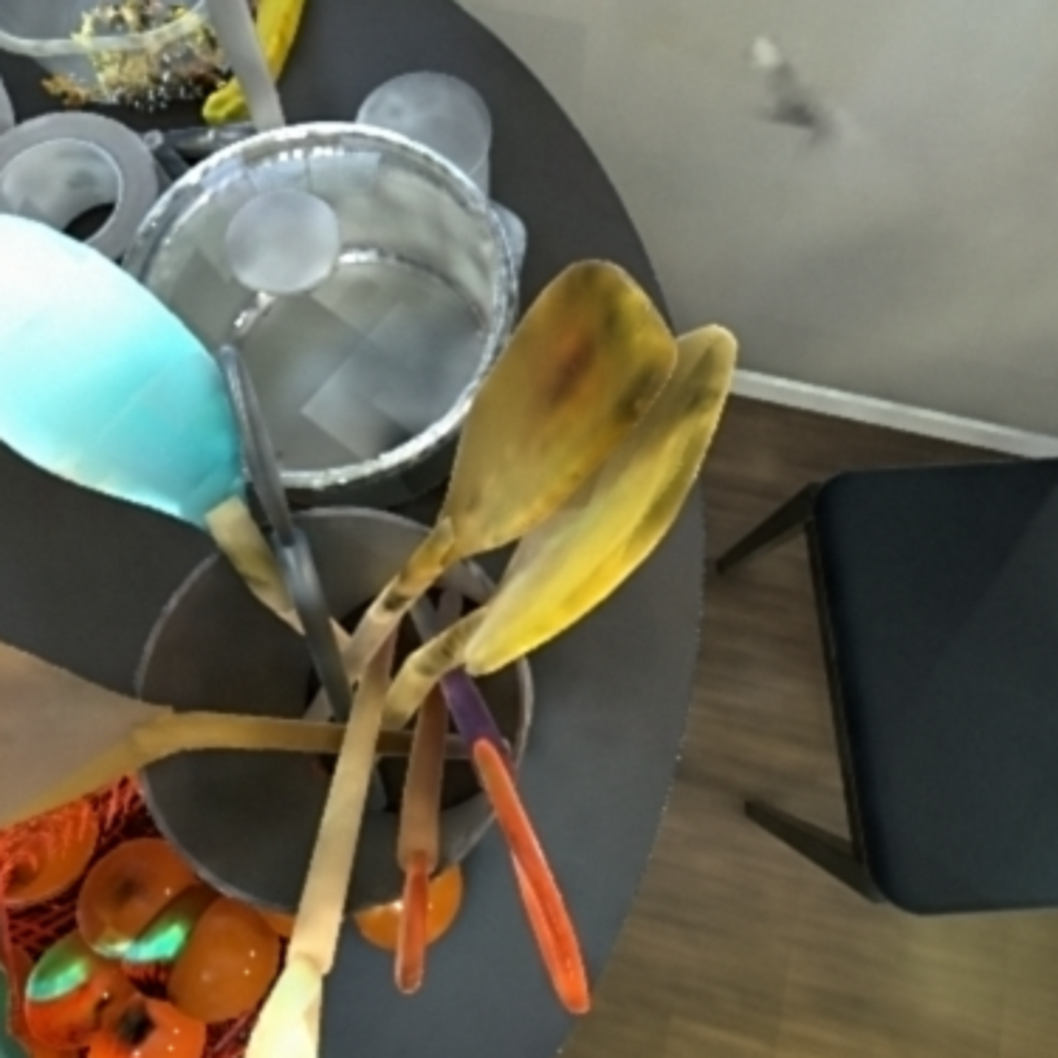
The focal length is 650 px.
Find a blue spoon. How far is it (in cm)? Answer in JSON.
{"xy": [80, 328], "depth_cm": 14.4}
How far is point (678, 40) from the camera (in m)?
0.61
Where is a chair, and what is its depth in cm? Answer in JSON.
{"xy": [1022, 661], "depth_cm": 63.1}
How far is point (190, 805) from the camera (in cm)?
22.5
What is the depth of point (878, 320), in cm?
91.8
